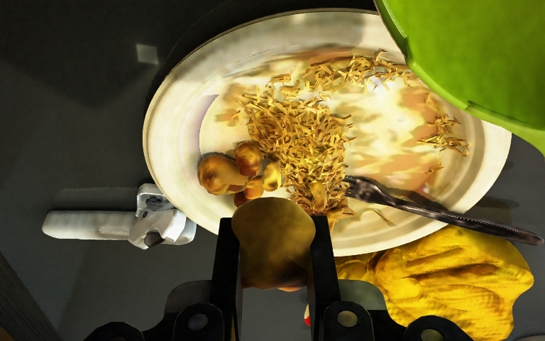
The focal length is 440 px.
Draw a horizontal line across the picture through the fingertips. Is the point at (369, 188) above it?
yes
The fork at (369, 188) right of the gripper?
yes
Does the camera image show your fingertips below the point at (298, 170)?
yes
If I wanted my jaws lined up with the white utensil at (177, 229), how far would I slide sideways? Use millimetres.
left 71 millimetres
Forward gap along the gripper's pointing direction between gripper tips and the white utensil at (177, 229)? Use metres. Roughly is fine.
roughly 0.14 metres
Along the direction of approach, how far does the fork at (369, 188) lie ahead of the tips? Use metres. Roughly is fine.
roughly 0.14 metres
